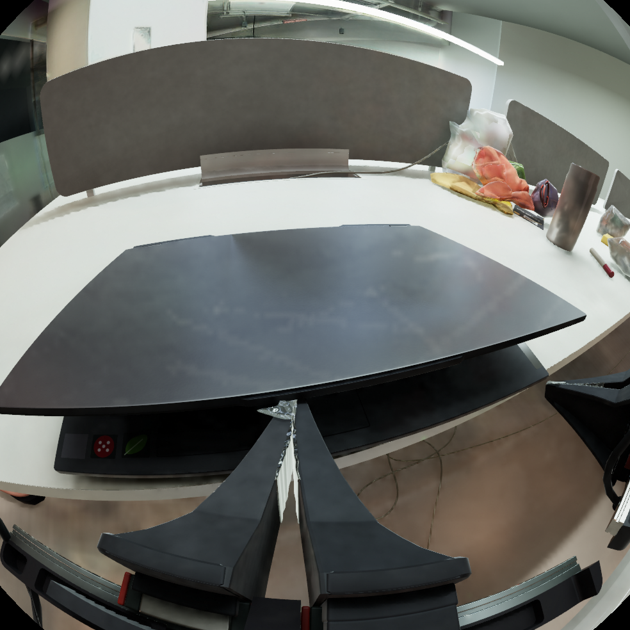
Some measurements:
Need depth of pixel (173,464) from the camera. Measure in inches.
4.9 in.
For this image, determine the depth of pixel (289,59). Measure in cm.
48.6 cm.
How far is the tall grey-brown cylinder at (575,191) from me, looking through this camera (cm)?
36.3 cm.
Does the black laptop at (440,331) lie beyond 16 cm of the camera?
Nope.
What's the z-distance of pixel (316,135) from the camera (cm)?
63.9 cm.
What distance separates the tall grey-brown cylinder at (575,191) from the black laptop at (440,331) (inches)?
22.0 in.
